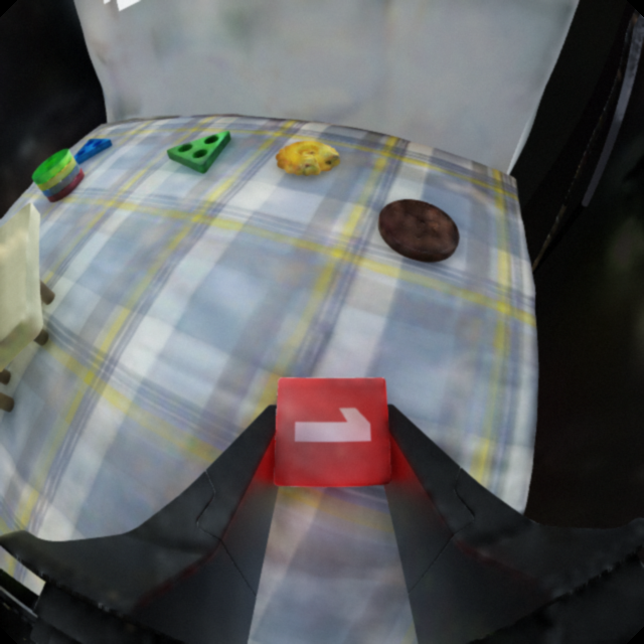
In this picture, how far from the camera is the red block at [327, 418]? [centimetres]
7.6 cm.
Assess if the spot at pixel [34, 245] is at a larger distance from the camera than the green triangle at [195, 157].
No.
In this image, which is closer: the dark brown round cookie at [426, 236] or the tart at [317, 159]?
The dark brown round cookie.
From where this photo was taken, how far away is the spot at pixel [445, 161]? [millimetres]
198 mm.
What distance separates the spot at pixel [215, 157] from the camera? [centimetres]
19.7 cm.
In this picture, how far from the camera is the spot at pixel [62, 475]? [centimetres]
9.3 cm.
